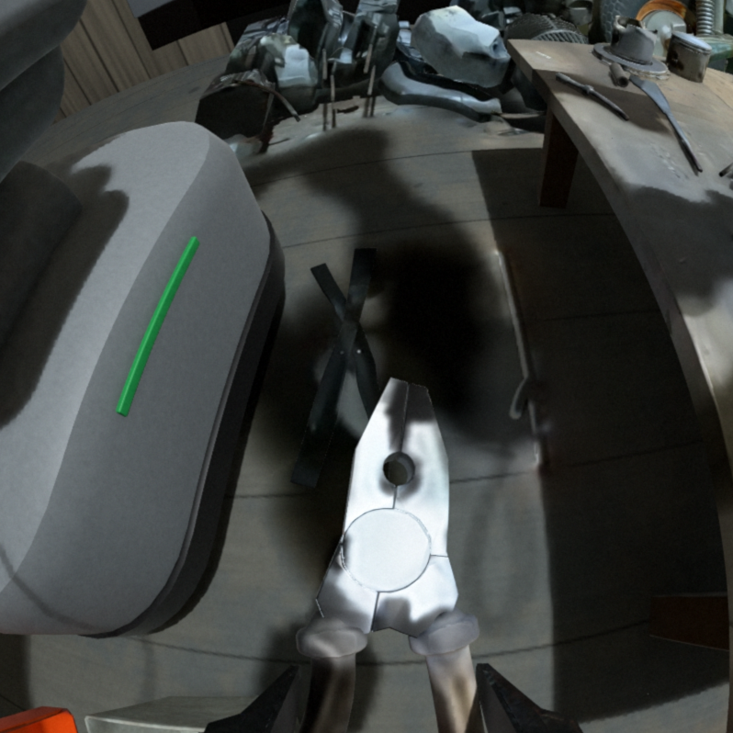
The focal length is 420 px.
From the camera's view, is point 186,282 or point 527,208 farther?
point 527,208

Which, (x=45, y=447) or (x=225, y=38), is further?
(x=225, y=38)

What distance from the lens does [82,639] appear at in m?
0.370

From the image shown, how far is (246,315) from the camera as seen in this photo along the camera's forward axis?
0.420 meters

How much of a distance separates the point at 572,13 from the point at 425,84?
0.320 metres

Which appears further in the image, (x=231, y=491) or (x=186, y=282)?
(x=231, y=491)

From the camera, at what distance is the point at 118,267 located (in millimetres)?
268

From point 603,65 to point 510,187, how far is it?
0.255 m

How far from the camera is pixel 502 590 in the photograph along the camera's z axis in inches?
13.60

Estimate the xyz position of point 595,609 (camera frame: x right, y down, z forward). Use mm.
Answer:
(225, 238, 315)

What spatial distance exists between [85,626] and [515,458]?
1.446ft

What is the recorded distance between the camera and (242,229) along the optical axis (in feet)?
1.294

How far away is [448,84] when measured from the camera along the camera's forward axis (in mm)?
652

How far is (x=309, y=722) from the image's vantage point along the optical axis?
0.074m

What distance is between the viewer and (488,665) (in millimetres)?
82

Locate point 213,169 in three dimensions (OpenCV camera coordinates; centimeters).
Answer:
(-14.5, -18.6, 34.4)

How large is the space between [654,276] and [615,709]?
0.405 meters
